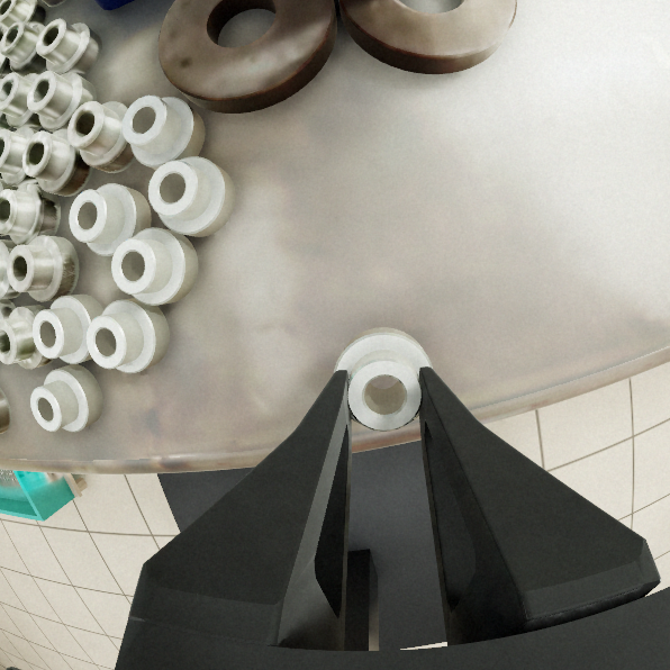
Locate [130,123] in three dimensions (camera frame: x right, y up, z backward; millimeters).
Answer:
(-77, 73, -122)

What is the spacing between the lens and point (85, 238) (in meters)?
0.130

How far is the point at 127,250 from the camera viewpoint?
12.9 centimetres

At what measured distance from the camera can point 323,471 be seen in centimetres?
6.6

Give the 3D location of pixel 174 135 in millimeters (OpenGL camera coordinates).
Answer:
(-62, 71, -131)

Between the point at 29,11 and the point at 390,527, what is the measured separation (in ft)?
2.670

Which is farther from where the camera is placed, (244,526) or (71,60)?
(71,60)

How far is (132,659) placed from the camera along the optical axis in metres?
0.032

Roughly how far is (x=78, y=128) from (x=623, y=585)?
7.76 inches

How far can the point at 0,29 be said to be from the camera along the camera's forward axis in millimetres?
133

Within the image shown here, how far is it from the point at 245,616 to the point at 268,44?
0.537ft

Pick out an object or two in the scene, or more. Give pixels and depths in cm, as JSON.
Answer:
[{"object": "bushing", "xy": [51, 168], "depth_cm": 13.2}, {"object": "brown steel ring", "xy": [182, 55], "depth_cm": 12.7}]

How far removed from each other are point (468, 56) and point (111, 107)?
146mm

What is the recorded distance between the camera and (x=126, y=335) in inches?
5.33

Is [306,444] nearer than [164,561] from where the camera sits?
No

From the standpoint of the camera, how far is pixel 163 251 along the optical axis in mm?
136

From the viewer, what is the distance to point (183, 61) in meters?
0.127

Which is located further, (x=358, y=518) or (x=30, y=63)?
(x=358, y=518)
